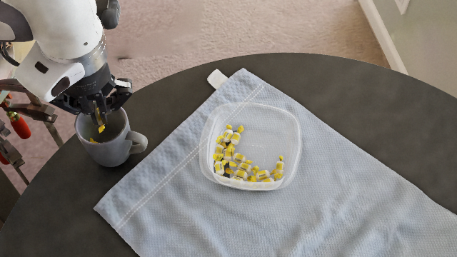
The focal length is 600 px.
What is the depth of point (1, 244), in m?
1.024
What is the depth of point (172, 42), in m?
2.184
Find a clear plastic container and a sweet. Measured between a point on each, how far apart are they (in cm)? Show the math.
Clear plastic container: pixel (261, 145), depth ≈ 111.2 cm
Sweet: pixel (238, 156), depth ≈ 108.5 cm
Difference across the image ≈ 4.8 cm
Depth difference = 111.2 − 108.5 = 2.7 cm
Straight-line distance = √(difference across the image² + depth difference²) = √(4.8² + 2.7²) = 5.5 cm
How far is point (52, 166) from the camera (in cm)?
109.9
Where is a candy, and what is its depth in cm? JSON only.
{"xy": [221, 169], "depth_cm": 107.2}
